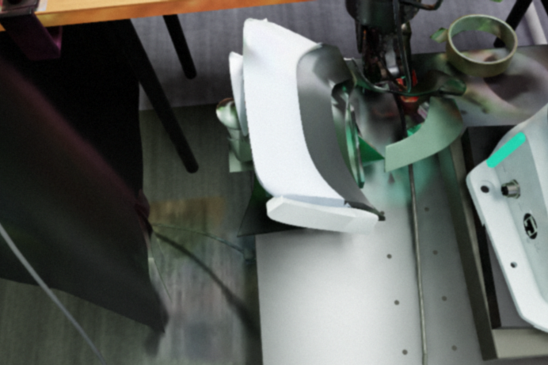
The tape roll at pixel 487,20 has a width of 8.4 cm.
Of the tape roll at pixel 487,20 and the curved white shell at pixel 301,102, the more distant from the viewpoint is the tape roll.
